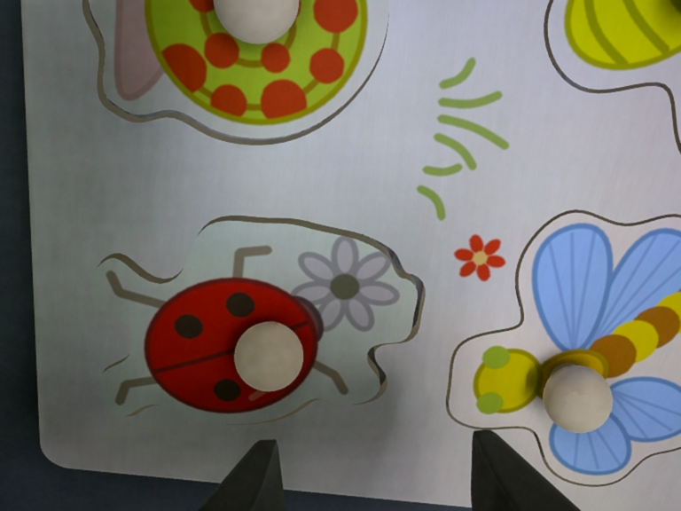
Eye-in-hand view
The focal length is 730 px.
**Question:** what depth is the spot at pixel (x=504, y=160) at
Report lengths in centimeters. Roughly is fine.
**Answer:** roughly 13 cm

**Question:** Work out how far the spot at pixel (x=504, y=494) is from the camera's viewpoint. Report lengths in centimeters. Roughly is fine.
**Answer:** roughly 9 cm

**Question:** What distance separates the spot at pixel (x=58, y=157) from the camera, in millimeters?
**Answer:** roughly 125 mm

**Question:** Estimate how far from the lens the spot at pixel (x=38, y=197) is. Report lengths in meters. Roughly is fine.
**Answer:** roughly 0.13 m

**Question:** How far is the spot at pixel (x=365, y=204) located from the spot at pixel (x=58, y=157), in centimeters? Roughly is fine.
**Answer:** roughly 5 cm

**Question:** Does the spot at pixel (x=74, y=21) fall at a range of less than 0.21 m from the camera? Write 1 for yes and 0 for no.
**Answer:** 1

